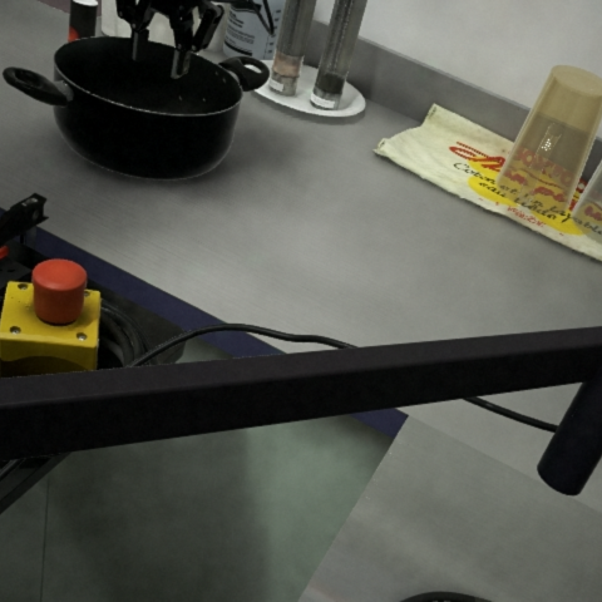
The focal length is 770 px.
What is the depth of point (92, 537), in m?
1.155
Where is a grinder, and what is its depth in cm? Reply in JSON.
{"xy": [335, 48], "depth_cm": 129.2}
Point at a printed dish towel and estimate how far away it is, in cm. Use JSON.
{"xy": [458, 142], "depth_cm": 140.9}
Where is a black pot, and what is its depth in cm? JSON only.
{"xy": [104, 94], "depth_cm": 112.1}
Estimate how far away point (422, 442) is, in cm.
76.0
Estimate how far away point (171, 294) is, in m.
0.832
